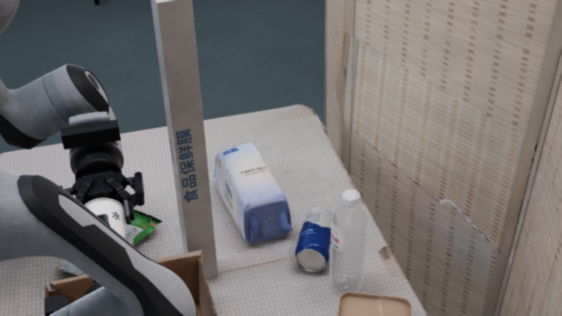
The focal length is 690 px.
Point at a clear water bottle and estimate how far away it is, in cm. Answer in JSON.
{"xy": [344, 269], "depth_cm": 119.1}
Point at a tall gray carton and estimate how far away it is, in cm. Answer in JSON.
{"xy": [181, 47], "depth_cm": 100.0}
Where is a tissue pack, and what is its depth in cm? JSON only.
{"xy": [234, 170], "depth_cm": 137.1}
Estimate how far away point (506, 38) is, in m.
1.290
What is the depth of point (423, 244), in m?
1.711
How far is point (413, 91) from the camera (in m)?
1.531
